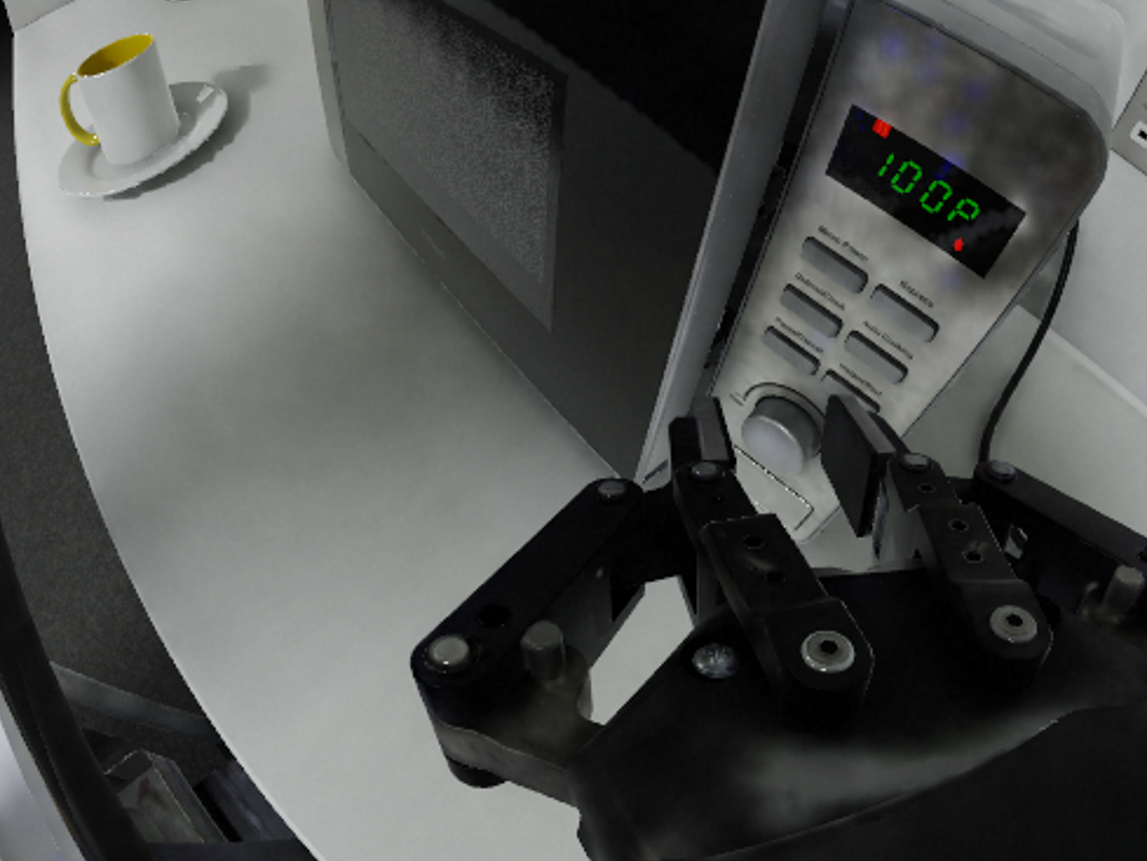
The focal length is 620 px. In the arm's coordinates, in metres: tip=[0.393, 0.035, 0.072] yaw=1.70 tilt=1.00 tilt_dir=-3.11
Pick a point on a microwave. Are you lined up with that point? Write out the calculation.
Microwave: pixel (589, 186)
Spot straight below the gripper: (671, 591)
Offset right in the image ≈ -0.054 m
Offset up in the image ≈ 0.084 m
Image right, in the arm's axes = (cos(yaw), sin(yaw)) = (cos(1.70), sin(1.70)) = (-0.129, 0.992)
Image up, in the arm's axes = (-sin(yaw), cos(yaw)) = (-0.992, -0.129)
Move = offset right × image right + offset up × image up = -0.054 × (-0.129, 0.992) + 0.084 × (-0.992, -0.129) = (-0.076, -0.064) m
New position = tip + move = (0.393, 0.035) + (-0.076, -0.064) = (0.317, -0.029) m
Length of the move = √((-0.076)² + (-0.064)²) = 0.099 m
Lined up (within 0.02 m)? 0.099 ≥ 0.02, so no
